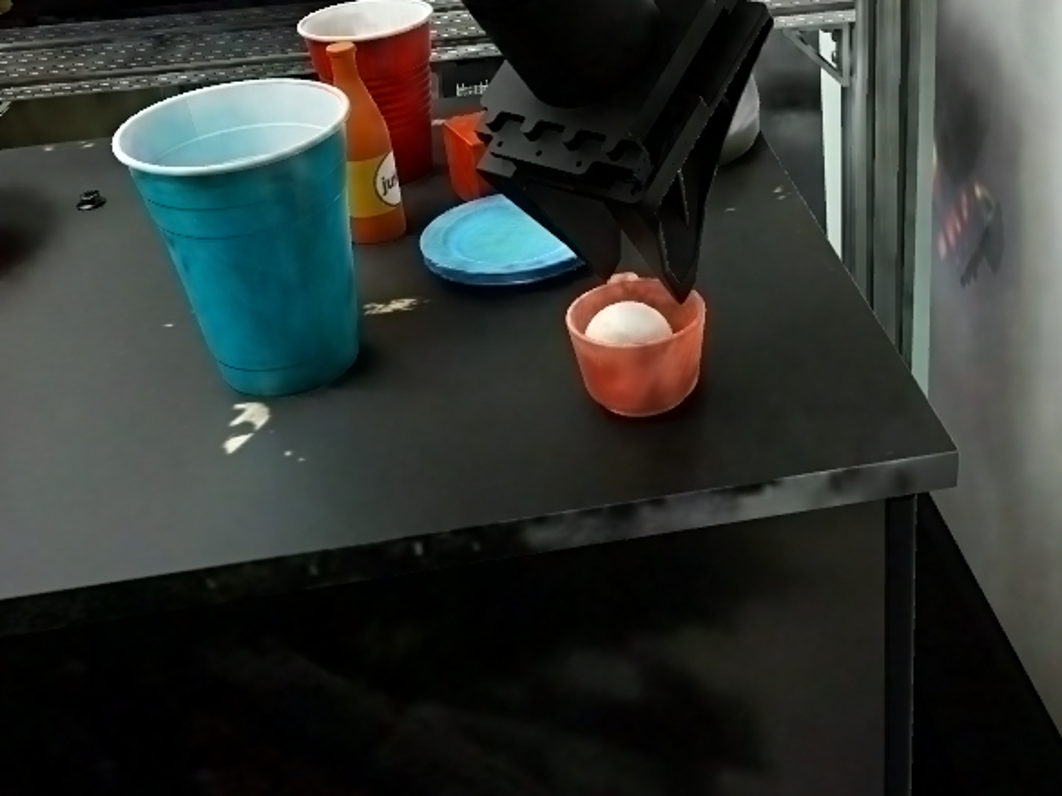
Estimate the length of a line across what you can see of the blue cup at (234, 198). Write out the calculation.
Actual size ≈ 14.1 cm
Endpoints: (230, 83), (241, 393)
Size in the image = sqrt((241 - 230)^2 + (393 - 83)^2) = 310 px
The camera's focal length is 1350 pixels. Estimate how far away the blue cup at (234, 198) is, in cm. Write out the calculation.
Depth = focal length * actual size / size in the image = 1350 * 14.1 / 310 = 61.4 cm
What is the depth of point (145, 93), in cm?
158.5
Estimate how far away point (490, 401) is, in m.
0.593
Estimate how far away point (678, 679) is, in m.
0.576
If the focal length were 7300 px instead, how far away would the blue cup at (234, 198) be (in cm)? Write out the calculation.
Depth = focal length * actual size / size in the image = 7300 * 14.1 / 310 = 332.0 cm
